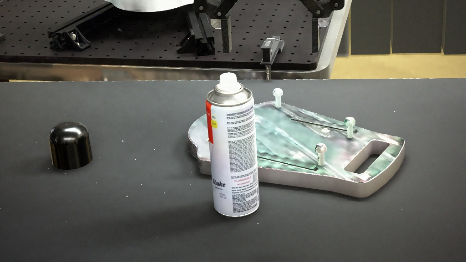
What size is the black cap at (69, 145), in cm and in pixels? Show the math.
True span ≈ 6.4 cm
Edge pixels: (65, 120), (74, 169)
Span in pixels = √((74 - 65)² + (169 - 120)²) = 50 px
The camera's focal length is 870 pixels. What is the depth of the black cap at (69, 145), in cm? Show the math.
Depth = focal length × true span / span in pixels = 870 × 6.4 / 50 = 111.4 cm
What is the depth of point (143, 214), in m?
1.002
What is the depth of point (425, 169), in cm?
105.4
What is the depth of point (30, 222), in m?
1.002
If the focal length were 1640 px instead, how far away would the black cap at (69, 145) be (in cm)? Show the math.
Depth = focal length × true span / span in pixels = 1640 × 6.4 / 50 = 209.9 cm
